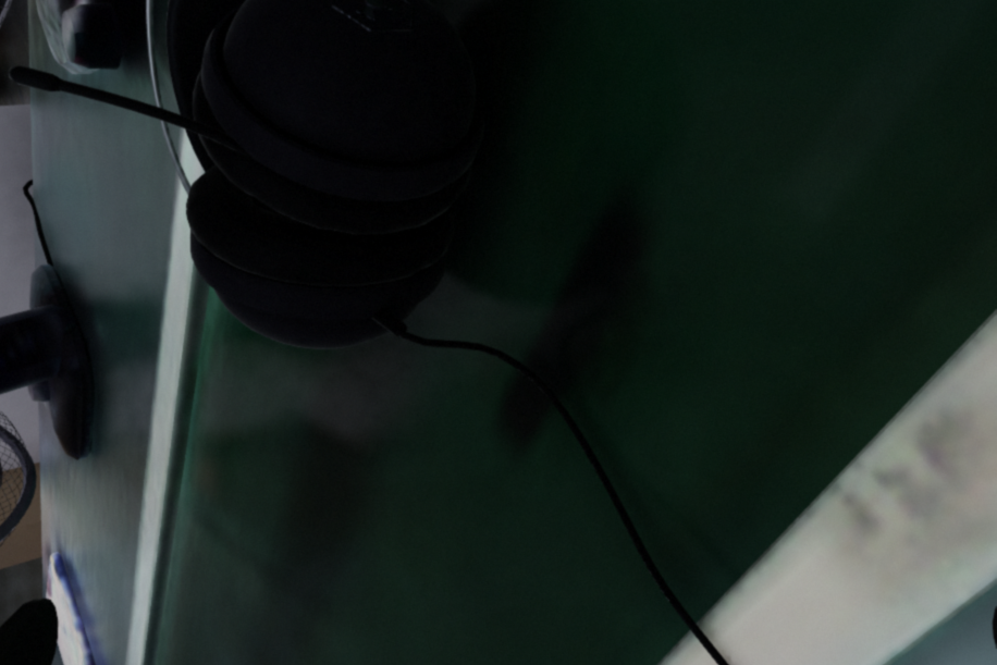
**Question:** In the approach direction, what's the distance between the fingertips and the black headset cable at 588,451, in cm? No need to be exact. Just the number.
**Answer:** 18

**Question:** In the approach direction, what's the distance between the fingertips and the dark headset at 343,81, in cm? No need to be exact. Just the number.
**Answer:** 21

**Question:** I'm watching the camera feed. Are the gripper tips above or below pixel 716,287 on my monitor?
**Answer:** below

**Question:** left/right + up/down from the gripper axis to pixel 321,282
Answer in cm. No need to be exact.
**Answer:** left: 5, down: 8

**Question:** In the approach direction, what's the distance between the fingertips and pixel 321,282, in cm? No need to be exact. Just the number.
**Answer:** 21

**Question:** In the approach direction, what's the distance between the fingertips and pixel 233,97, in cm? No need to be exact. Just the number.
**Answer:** 22

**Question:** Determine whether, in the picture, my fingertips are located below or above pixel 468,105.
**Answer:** below

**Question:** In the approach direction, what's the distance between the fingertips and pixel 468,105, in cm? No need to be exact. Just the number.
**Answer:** 23

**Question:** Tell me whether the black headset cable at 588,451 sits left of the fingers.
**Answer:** no

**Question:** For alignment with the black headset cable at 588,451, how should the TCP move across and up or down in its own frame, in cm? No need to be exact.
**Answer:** right: 4, down: 13

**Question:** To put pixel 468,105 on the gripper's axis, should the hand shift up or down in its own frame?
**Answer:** down

